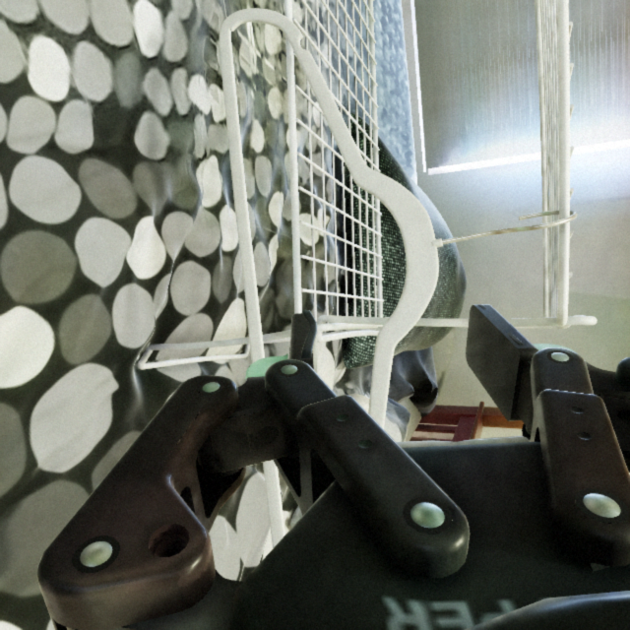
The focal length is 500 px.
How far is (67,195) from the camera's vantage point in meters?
0.382

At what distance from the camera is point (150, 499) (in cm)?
8.3

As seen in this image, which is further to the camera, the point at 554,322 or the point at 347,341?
the point at 347,341

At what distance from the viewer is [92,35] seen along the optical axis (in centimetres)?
39.7

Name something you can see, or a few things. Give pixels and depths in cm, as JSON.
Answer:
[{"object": "wire shelf", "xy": [556, 82], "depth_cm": 40.2}, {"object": "white hanger", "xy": [413, 290], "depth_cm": 34.0}, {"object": "white wire rack", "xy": [291, 106], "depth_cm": 39.4}]

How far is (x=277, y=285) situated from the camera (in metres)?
0.709

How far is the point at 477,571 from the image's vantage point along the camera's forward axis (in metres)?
0.071

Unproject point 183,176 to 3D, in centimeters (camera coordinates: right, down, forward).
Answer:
(-13.2, -13.9, 50.5)

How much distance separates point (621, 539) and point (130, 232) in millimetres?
413

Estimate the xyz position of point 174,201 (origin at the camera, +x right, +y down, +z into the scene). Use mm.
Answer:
(-138, -112, 494)

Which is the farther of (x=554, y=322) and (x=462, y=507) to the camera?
(x=554, y=322)

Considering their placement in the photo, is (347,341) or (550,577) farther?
(347,341)

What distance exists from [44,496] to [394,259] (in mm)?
662

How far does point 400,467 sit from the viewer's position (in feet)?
0.269

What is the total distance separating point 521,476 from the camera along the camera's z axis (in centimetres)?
8.9

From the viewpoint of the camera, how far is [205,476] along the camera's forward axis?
121 mm

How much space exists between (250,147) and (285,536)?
629 mm

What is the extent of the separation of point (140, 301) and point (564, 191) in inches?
13.48
